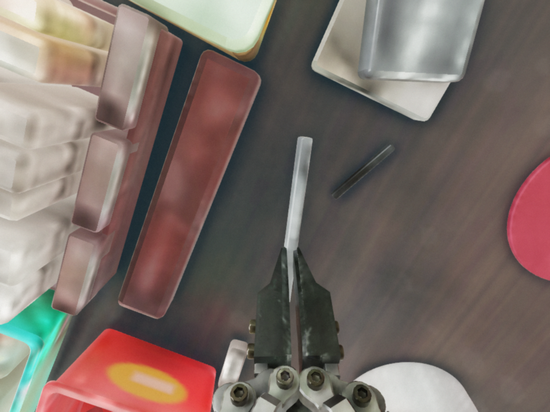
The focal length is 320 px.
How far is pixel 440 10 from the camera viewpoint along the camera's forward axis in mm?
124

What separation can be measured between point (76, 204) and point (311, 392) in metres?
0.126

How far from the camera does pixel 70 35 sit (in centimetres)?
10.6

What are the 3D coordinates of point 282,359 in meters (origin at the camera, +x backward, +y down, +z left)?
(-0.103, 0.050, -0.002)

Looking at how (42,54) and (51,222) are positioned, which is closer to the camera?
(42,54)

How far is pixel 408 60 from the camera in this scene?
131 mm

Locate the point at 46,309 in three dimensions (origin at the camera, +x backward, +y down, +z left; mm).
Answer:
(-175, 57, 126)

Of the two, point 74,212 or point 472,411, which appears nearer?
point 74,212

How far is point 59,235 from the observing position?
14.6cm

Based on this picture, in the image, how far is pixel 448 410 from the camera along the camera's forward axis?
7.35 inches

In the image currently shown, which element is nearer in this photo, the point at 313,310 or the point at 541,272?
the point at 313,310

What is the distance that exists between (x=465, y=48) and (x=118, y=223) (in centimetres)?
18.2

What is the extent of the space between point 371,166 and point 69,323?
21.7cm

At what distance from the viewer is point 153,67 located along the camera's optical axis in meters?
0.136

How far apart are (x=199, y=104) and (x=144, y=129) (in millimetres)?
31

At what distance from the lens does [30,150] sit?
0.364ft

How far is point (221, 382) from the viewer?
0.219 m
